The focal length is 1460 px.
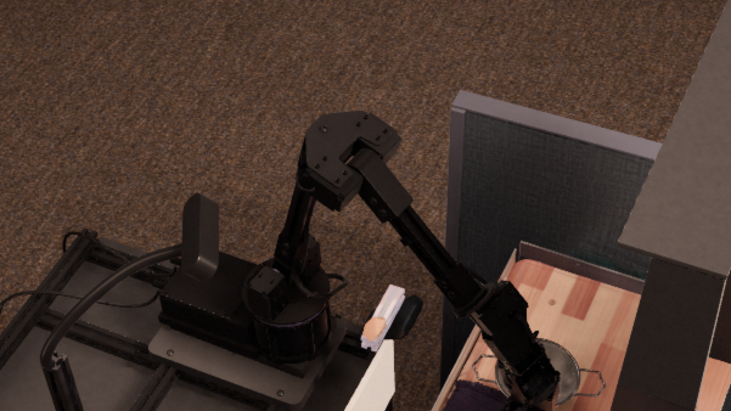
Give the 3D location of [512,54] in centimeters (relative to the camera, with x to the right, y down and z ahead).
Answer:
(28.9, -29.7, 285.8)

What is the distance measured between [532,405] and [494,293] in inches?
6.56

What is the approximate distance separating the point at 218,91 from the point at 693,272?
1.805m

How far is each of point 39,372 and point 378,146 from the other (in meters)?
0.602

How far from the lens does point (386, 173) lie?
1.398m

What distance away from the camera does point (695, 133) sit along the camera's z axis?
1199mm

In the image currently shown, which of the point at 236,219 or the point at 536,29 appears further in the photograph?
the point at 536,29

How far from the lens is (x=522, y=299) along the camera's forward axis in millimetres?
1433

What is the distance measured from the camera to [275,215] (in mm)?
2586

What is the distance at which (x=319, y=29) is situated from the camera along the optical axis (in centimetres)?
292.6

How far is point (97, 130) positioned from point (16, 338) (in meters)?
1.045

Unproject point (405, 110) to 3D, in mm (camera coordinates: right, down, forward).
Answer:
(76, -181, 2760)

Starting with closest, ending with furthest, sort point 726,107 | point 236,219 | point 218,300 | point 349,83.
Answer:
point 726,107 → point 218,300 → point 236,219 → point 349,83

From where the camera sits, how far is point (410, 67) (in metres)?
2.841

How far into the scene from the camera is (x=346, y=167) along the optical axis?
1.380 meters

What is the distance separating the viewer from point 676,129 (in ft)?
3.944

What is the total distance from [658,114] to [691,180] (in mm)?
1600

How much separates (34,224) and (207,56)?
0.516 metres

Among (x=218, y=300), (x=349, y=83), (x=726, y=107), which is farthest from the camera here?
(x=349, y=83)

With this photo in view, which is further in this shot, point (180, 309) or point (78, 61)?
point (78, 61)

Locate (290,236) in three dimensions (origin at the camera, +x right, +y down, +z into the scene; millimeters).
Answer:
(-80, 33, 1553)

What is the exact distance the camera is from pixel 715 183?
1.160 m

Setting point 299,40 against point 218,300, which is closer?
point 218,300
